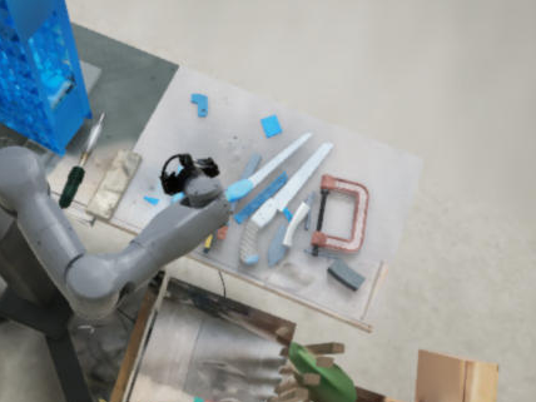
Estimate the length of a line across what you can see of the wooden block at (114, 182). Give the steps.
Real size ≈ 22.6 cm
Endpoints: (96, 217), (131, 151)
Size in the image = √((131 − 96)² + (217 − 151)²) = 75 px
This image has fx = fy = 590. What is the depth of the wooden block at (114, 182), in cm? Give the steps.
Distance from the camera = focal length × real size ÷ size in the image = 590 × 22.6 ÷ 75 = 177.8 cm
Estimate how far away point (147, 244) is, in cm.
116.0
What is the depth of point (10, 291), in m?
2.240
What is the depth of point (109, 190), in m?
1.668
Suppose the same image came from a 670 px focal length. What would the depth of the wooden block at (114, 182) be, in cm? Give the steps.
Distance from the camera = focal length × real size ÷ size in the image = 670 × 22.6 ÷ 75 = 201.9 cm
